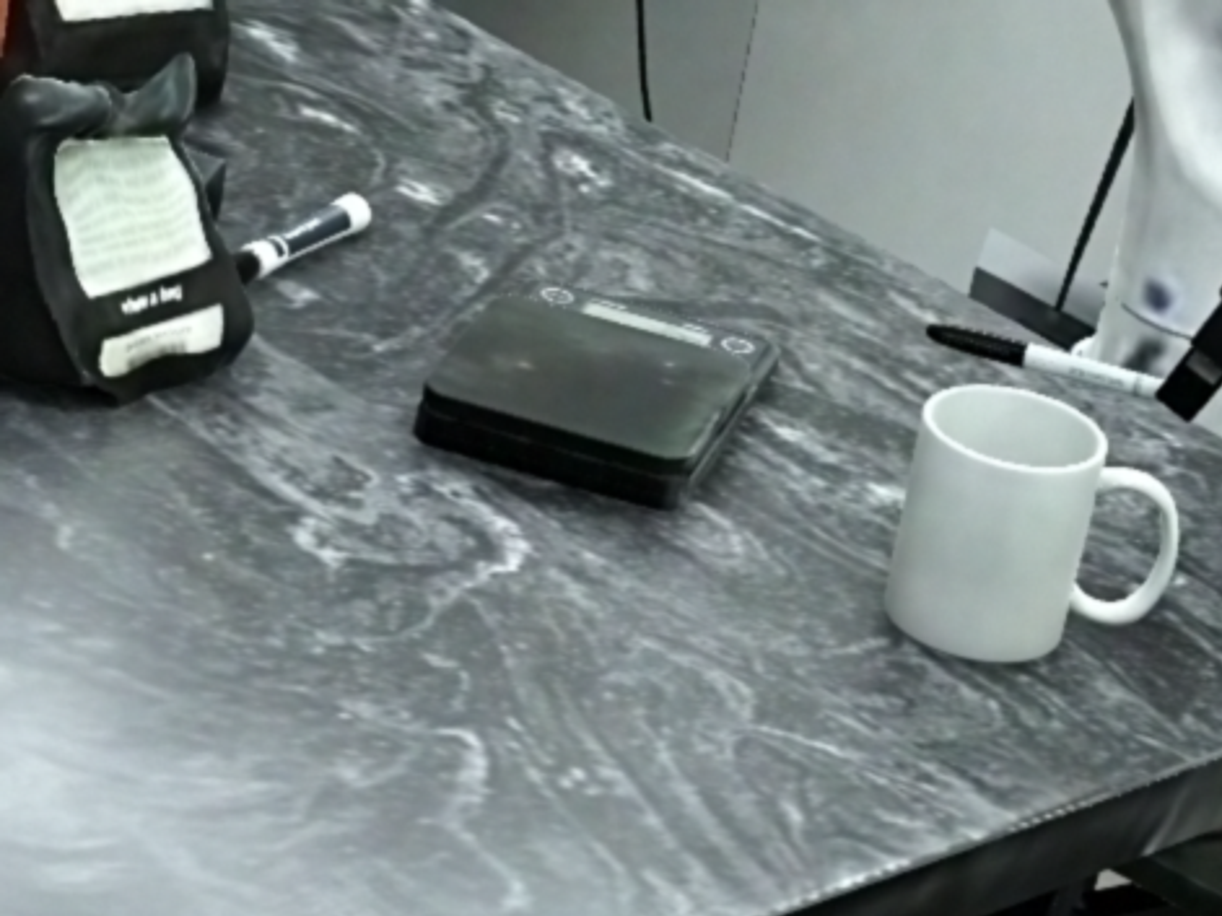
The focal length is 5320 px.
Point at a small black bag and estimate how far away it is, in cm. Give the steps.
Location: (118, 255)
Opposite edges: (90, 85), (134, 399)
Size in the image = sqrt((134 - 90)**2 + (399 - 85)**2) = 317 px
Physical size ~ 14.4 cm
Depth = focal length * physical size / size in the image = 5320 * 14.4 / 317 = 241.7 cm
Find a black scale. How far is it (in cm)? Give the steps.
Location: (504, 374)
Opposite edges: (449, 352), (733, 430)
Size in the image = sqrt((733 - 449)**2 + (430 - 352)**2) = 295 px
Physical size ~ 13.4 cm
Depth = focal length * physical size / size in the image = 5320 * 13.4 / 295 = 241.7 cm
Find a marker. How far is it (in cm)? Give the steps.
Location: (1088, 372)
Opposite edges: (1025, 355), (1156, 390)
Size in the image = sqrt((1156 - 1025)**2 + (390 - 355)**2) = 136 px
Physical size ~ 6.5 cm
Depth = focal length * physical size / size in the image = 5320 * 6.5 / 136 = 254.3 cm
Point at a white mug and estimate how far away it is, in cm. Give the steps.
Location: (969, 525)
Opposite edges: (903, 506), (1174, 562)
Size in the image = sqrt((1174 - 903)**2 + (562 - 506)**2) = 277 px
Physical size ~ 12.2 cm
Depth = focal length * physical size / size in the image = 5320 * 12.2 / 277 = 234.3 cm
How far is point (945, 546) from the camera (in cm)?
228.7
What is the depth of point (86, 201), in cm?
235.2
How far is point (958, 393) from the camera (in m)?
2.321
